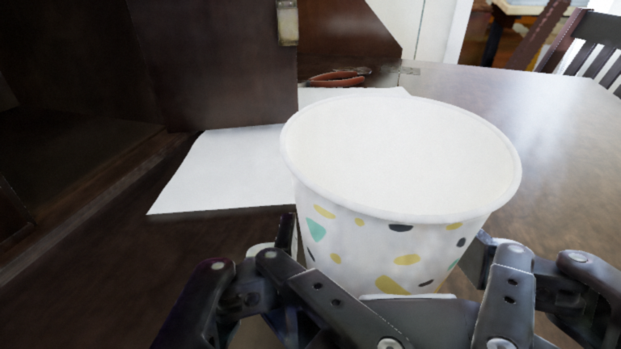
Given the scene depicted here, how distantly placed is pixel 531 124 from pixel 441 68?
0.233 metres

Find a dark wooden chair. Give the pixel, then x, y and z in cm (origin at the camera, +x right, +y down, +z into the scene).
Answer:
[598,25], at (70.1, -36.3, 74.4)

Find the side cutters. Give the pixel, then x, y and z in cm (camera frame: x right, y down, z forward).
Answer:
(315,80), at (0.9, -15.2, 49.5)

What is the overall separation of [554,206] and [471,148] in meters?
0.189

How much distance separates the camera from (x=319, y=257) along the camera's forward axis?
0.397 ft

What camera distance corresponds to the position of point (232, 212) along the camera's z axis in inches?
9.80

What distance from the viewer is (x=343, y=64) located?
59.0cm

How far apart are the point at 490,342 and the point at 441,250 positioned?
0.099 ft

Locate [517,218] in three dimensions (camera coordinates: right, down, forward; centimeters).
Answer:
(16.6, 3.5, 24.6)

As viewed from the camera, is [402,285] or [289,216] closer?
[402,285]

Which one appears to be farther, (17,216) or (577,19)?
(577,19)

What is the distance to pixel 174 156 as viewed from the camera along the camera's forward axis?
0.320 metres

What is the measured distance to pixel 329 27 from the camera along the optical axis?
62.7 cm

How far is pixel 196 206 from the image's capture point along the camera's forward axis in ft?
0.824

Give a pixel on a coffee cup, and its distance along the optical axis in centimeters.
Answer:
[374, 170], 17.3 centimeters

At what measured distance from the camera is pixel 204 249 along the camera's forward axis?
0.217 meters

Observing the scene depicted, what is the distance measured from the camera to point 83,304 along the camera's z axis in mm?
184

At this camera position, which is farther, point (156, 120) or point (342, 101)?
point (156, 120)

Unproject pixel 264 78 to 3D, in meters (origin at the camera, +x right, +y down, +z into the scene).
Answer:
(-0.050, -0.104, 0.332)

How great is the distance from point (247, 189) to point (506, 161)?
0.673ft
